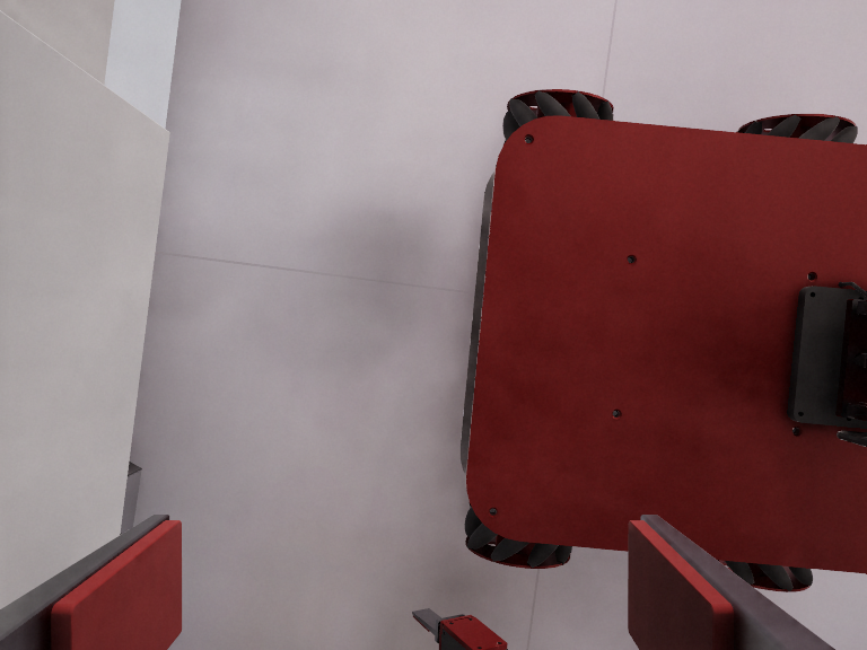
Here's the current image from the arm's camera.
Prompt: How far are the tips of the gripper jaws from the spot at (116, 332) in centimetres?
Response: 30.1

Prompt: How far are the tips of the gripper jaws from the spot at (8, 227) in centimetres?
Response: 23.5

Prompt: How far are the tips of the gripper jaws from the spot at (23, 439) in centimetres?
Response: 24.4

